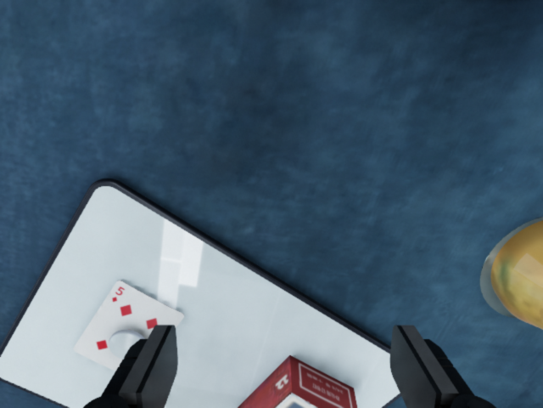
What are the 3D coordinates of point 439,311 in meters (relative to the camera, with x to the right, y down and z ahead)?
(0.132, 0.085, 0.283)

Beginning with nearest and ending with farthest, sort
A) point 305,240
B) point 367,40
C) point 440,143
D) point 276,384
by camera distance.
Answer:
point 367,40, point 440,143, point 305,240, point 276,384

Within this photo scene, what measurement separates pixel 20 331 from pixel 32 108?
0.185m

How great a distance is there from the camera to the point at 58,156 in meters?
0.233

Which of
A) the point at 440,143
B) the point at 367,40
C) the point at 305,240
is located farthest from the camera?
the point at 305,240

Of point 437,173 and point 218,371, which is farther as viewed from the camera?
point 218,371

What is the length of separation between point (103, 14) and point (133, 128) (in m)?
0.064

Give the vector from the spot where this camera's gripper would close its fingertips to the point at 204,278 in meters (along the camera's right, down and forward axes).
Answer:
(-0.054, 0.001, 0.118)

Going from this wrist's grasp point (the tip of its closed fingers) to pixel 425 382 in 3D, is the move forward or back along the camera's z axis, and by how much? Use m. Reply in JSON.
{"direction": "back", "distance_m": 0.037}

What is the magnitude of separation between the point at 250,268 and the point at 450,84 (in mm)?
176

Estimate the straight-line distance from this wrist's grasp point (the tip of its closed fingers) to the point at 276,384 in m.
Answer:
0.168

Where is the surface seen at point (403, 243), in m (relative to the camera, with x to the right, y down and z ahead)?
(0.095, 0.028, 0.258)

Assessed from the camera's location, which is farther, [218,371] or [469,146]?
[218,371]

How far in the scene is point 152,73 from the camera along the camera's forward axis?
0.211 metres

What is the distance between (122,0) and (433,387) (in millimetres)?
228

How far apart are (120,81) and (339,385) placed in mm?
285

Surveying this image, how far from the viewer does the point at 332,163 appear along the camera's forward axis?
0.765 feet

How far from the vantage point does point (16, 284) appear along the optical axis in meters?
0.277

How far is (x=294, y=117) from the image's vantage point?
0.725 feet

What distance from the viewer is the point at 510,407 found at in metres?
0.329

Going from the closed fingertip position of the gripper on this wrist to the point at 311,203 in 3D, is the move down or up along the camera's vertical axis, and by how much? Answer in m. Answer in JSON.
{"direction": "up", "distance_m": 0.055}

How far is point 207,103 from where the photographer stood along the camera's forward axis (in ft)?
0.715

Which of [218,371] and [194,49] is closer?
[194,49]

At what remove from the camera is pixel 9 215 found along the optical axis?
25.2 cm

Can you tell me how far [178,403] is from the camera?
32.3 cm

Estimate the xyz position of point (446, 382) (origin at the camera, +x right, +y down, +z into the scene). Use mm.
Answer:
(53, 53, 108)

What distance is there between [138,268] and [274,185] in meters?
0.118
